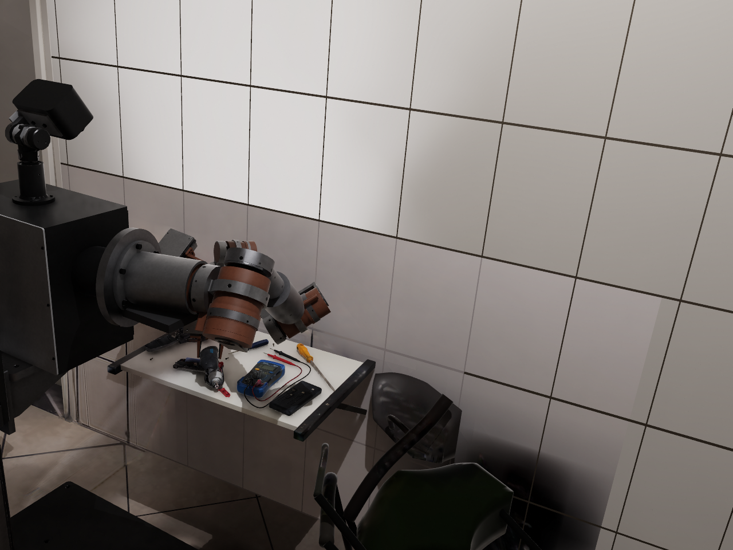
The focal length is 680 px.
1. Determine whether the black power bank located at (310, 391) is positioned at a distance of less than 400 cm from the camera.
yes
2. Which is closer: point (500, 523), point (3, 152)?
point (500, 523)
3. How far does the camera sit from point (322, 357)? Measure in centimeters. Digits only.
199
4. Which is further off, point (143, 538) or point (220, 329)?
point (143, 538)
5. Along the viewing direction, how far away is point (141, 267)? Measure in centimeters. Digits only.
115
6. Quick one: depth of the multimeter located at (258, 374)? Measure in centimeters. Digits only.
180
